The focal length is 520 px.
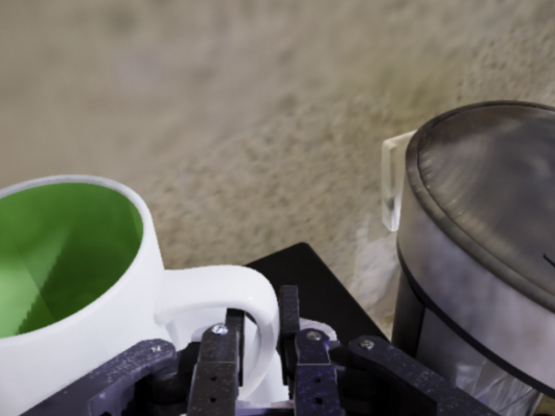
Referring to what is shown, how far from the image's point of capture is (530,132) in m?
0.343

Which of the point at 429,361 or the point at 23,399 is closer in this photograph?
the point at 23,399

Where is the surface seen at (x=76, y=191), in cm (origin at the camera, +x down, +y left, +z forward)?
(-0.7, 8.3, 21.0)

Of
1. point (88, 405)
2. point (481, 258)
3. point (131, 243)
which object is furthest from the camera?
point (481, 258)

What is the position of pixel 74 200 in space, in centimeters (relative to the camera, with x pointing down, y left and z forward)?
(-0.3, 8.5, 21.3)

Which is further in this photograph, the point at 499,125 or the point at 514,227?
the point at 499,125

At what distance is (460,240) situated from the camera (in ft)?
0.923

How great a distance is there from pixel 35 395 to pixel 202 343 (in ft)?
0.186

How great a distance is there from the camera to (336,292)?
0.398 metres

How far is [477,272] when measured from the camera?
28.0 centimetres

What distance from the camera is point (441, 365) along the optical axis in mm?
356

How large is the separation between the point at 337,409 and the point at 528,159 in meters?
0.251

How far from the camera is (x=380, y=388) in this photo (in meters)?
0.170

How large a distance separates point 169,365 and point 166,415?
17mm

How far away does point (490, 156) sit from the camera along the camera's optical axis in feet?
1.064

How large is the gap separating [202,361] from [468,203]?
0.201 metres

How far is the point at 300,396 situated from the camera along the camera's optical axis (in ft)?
0.433

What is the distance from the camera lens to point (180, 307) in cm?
18.3

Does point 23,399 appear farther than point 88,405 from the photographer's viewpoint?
Yes

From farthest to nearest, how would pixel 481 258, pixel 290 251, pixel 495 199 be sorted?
pixel 290 251, pixel 495 199, pixel 481 258

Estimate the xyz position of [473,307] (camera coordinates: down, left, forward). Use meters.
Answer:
(0.056, -0.111, 0.294)

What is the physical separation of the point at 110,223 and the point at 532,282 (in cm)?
20.6
